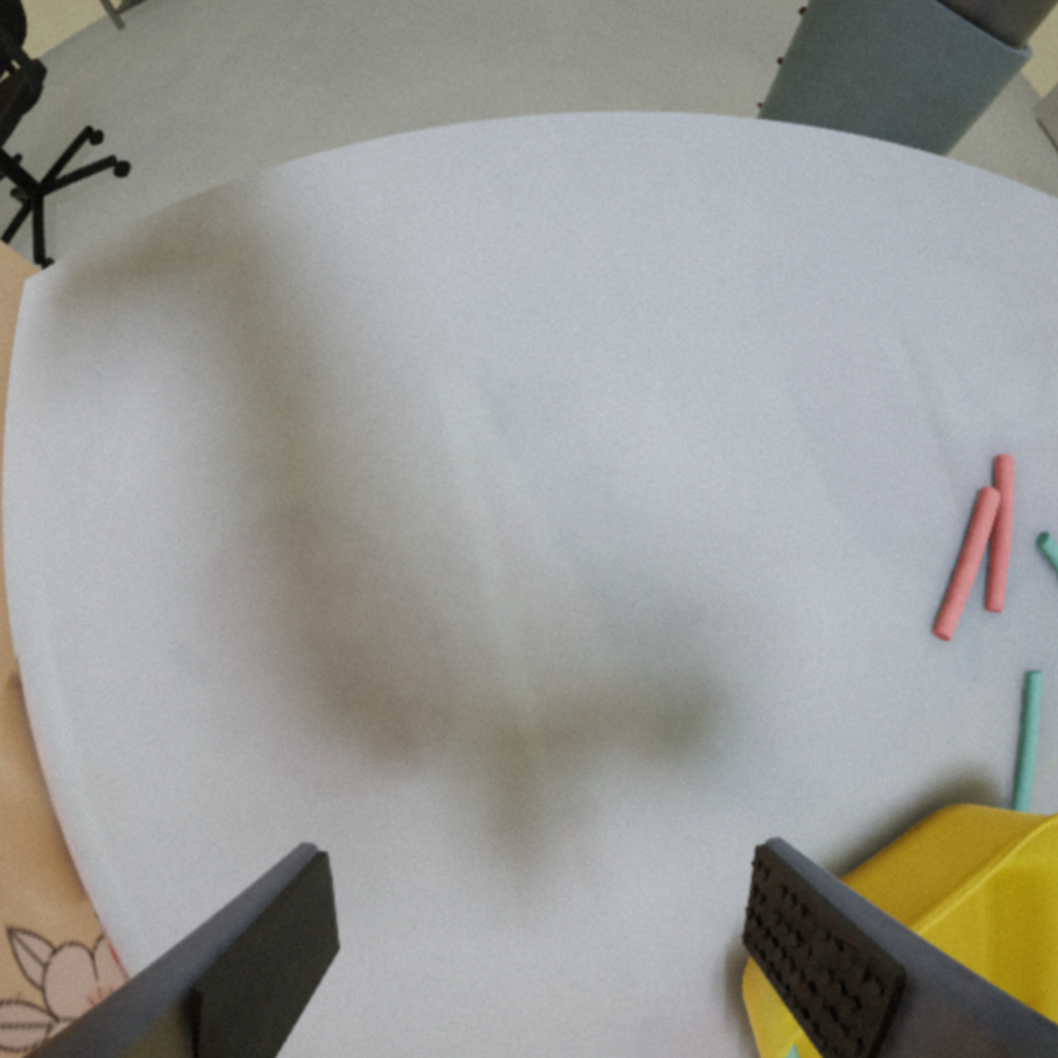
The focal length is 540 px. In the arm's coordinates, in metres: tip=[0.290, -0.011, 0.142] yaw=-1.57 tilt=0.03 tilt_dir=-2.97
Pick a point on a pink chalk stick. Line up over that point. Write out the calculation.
Pink chalk stick: pixel (948, 619)
Where the gripper would land: (535, 776)
Error right in the picture ≈ 0.169 m
Error up in the picture ≈ 0.049 m
Picture right, in the arm's axes = (cos(yaw), sin(yaw)) = (cos(-1.57), sin(-1.57)) = (0.001, -1.000)
Picture up, in the arm's axes = (-sin(yaw), cos(yaw)) = (1.000, 0.001)
Move = error right · picture right + error up · picture up = 0.169 · (0.001, -1.000) + 0.049 · (1.000, 0.001) = (0.049, -0.169) m
New position = tip + move = (0.290, -0.011) + (0.049, -0.169) = (0.339, -0.180) m
Distance to move = √(0.049² + (-0.169)²) = 0.176 m
Lined up already (within 0.02 m)? 0.176 ≥ 0.02, so no
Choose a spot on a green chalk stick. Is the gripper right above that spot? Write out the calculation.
Green chalk stick: pixel (1030, 708)
Where the gripper would land: (535, 776)
Error right in the picture ≈ 0.237 m
Error up in the picture ≈ 0.000 m
Picture right, in the arm's axes = (cos(yaw), sin(yaw)) = (cos(-1.57), sin(-1.57)) = (0.001, -1.000)
Picture up, in the arm's axes = (-sin(yaw), cos(yaw)) = (1.000, 0.001)
Move = error right · picture right + error up · picture up = 0.237 · (0.001, -1.000) + 0.000 · (1.000, 0.001) = (0.000, -0.237) m
New position = tip + move = (0.290, -0.011) + (0.000, -0.237) = (0.290, -0.248) m
Distance to move = √(0.000² + (-0.237)²) = 0.237 m
Lined up (within 0.02 m)? 0.237 ≥ 0.02, so no
